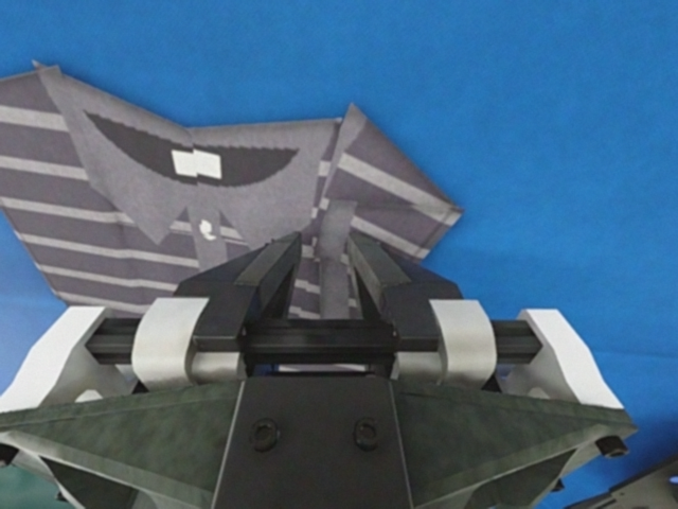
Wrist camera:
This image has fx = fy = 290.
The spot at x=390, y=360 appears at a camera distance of 8.7 cm.
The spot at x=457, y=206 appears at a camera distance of 14.8 cm.
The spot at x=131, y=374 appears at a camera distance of 10.1 cm.
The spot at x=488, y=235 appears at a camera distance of 16.1 cm.
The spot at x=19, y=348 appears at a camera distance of 29.2 cm.
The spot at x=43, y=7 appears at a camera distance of 12.0 cm.
